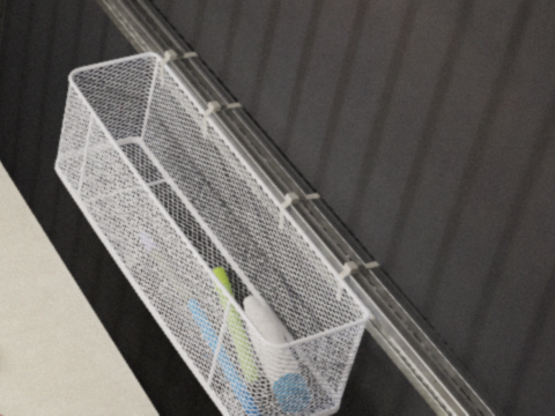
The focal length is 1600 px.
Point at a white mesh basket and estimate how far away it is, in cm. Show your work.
Pixel: (78, 154)
Edges: (138, 295), (269, 188)
Apparent size = sqrt((269 - 138)^2 + (295 - 188)^2) = 169 px
Actual size ≈ 15.0 cm
Distance from the camera = focal length * actual size / apparent size = 1600 * 15.0 / 169 = 142.0 cm
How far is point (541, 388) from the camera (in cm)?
115.8
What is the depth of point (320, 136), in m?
1.357
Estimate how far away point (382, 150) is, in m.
1.281
